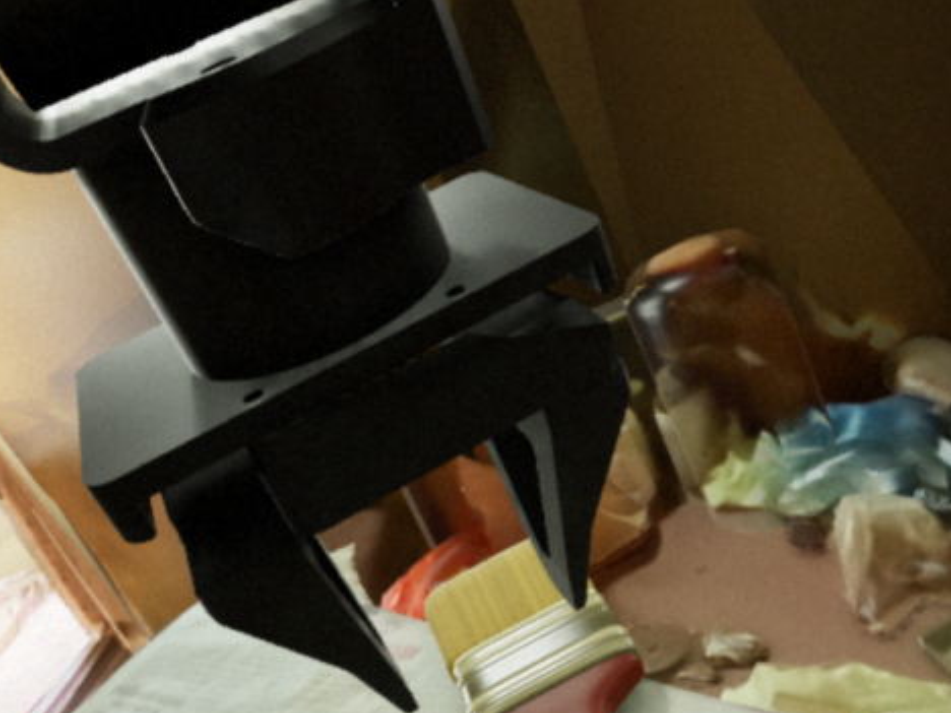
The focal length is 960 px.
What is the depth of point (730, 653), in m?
1.45
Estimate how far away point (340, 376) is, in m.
0.17
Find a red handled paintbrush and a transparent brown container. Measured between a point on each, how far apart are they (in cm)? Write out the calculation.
Red handled paintbrush: at (545, 689), depth ≈ 28.3 cm
Transparent brown container: at (726, 403), depth ≈ 164.6 cm
Difference across the image ≈ 37.8 cm
Depth difference = 164.6 − 28.3 = 136.3 cm
Straight-line distance = √(difference across the image² + depth difference²) = √(37.8² + 136.3²) = 141.4 cm
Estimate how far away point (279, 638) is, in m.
0.18
